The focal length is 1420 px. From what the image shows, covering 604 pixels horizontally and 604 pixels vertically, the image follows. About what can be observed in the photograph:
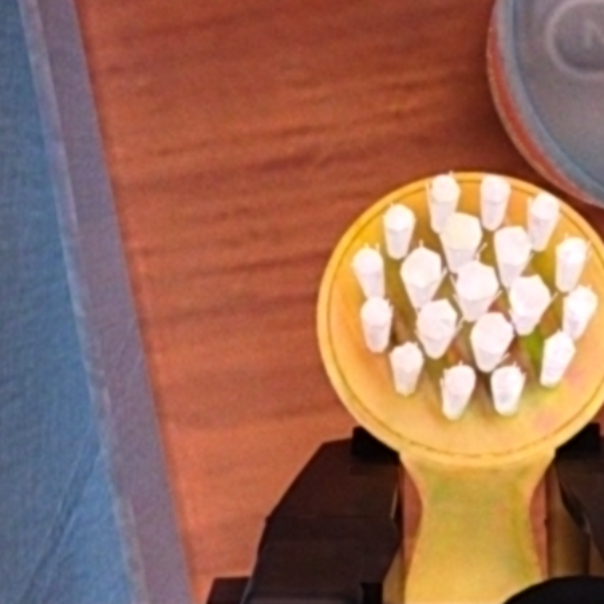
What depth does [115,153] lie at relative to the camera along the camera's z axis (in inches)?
11.76

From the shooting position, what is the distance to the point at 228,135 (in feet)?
0.971

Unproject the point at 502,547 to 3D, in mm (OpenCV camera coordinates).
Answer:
(28, 34, 198)

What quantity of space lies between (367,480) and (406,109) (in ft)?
0.414

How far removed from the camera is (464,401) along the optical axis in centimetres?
17.5

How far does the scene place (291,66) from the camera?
0.293m

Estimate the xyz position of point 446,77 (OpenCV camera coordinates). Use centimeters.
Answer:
(3.0, -4.6, 29.0)

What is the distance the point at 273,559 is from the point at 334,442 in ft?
0.120

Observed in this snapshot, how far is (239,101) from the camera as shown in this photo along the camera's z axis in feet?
0.967

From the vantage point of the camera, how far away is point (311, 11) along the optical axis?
0.291 meters

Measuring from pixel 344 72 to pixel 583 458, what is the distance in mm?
129

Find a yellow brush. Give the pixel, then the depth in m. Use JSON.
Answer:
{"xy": [498, 372], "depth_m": 0.172}

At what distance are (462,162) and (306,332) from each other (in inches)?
1.89

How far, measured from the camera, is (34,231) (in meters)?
0.467

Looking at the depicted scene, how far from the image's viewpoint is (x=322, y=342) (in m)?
0.189
